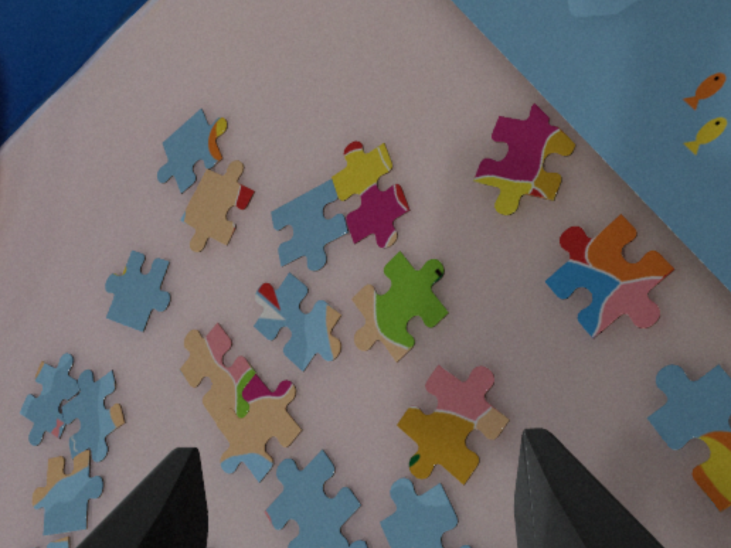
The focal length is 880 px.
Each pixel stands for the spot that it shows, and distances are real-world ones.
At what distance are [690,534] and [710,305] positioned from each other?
56 millimetres

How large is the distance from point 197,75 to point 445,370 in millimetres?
169

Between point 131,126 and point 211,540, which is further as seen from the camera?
point 131,126

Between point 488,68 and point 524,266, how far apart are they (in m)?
0.07

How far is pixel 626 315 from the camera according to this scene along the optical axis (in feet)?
0.75

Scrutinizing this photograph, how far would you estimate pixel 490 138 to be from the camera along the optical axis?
0.27 m

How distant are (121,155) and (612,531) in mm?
312

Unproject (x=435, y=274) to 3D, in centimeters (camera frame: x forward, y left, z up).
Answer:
(26.0, -2.1, 0.0)

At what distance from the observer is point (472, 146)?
0.879 feet

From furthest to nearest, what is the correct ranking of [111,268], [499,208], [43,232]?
1. [43,232]
2. [111,268]
3. [499,208]

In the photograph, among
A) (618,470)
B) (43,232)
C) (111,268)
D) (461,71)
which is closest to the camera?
(618,470)

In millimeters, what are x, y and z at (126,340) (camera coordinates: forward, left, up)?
(325, 89, -25)

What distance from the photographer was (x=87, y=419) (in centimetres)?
32.2

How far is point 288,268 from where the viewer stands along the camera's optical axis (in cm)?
29.3

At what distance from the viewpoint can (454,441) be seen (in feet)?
0.79

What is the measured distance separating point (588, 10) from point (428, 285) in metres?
0.09

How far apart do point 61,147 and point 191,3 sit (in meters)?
0.09

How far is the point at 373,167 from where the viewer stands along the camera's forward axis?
28.4 cm

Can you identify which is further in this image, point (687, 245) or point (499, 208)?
point (499, 208)

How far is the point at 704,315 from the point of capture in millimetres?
217

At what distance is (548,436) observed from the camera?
0.339ft

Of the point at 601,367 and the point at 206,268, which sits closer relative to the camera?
the point at 601,367

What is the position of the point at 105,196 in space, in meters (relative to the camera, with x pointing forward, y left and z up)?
(0.356, 0.106, 0.032)
